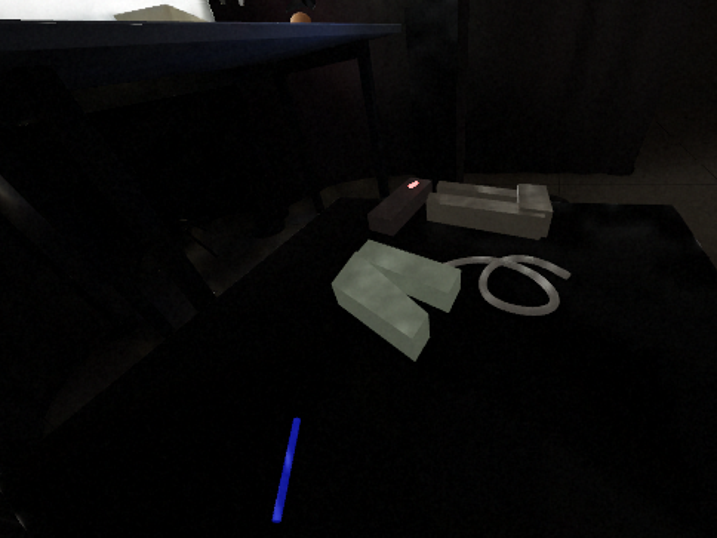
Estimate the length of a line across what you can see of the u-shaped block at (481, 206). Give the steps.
Physical size ~ 18.4 cm
Edge pixels: (426, 202), (552, 213)
Size in pixels = sqrt((552 - 426)**2 + (213 - 202)**2) = 126 px
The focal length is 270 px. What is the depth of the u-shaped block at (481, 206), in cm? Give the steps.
Distance = focal length * physical size / size in pixels = 270 * 18.4 / 126 = 39.4 cm
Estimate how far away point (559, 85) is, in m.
1.304
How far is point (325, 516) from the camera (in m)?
0.187
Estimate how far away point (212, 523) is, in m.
0.195
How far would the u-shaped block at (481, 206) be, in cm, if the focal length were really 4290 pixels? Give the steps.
Distance = focal length * physical size / size in pixels = 4290 * 18.4 / 126 = 626.5 cm
